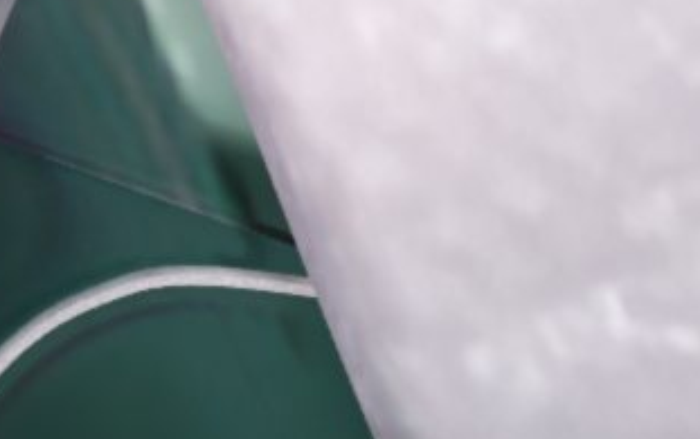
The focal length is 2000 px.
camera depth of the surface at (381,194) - 326 mm.
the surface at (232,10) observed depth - 328 mm.
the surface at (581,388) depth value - 319 mm.
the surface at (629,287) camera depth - 327 mm.
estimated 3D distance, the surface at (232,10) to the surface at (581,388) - 84 mm.
